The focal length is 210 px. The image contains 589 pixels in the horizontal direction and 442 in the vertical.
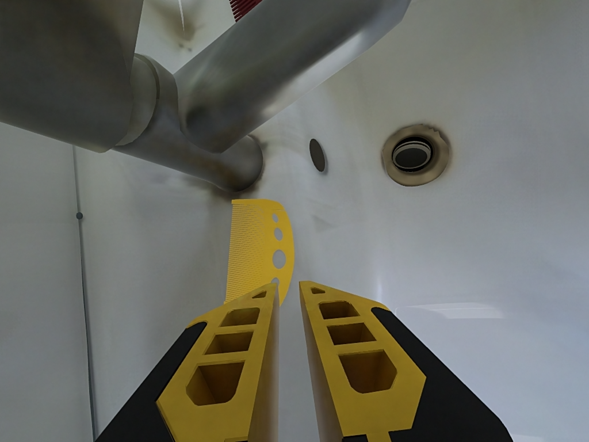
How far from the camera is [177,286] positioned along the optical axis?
0.151m

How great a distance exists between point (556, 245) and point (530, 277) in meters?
0.035

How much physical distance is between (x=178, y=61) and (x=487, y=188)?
0.315 m

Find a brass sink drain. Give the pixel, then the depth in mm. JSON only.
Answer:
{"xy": [417, 178], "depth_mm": 231}

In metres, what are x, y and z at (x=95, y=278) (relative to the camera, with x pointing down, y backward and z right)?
(0.035, -0.125, -0.121)

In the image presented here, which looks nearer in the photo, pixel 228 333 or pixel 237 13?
pixel 228 333

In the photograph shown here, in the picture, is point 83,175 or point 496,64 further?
point 496,64

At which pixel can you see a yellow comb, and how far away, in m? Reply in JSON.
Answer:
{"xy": [271, 208], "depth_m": 0.153}

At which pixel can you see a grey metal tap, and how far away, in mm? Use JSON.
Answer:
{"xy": [160, 131], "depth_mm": 85}

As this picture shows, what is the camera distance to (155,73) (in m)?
0.081

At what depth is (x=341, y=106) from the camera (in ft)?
0.777

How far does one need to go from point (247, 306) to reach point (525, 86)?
11.96 inches

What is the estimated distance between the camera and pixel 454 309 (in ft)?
0.634

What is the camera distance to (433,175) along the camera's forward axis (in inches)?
8.89

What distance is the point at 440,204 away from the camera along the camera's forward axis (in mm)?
221

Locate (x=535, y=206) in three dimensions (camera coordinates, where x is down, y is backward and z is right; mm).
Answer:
(-13, -188, 221)

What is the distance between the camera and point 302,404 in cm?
14.5

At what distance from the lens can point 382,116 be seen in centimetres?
24.3

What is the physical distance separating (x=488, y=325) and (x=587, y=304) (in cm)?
7.0

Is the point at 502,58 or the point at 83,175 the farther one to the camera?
the point at 502,58
